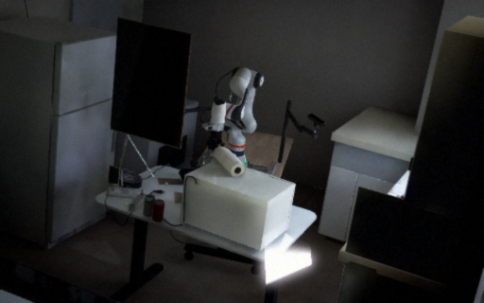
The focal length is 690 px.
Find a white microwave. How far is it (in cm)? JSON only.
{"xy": [222, 210], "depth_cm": 384.8}
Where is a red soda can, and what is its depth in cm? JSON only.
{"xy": [156, 207], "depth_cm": 396.3}
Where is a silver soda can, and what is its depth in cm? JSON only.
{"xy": [146, 209], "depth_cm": 402.4}
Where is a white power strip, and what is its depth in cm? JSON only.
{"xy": [134, 206], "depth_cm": 407.1}
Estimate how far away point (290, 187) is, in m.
3.96
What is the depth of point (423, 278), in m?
3.38
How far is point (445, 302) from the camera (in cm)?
319.1
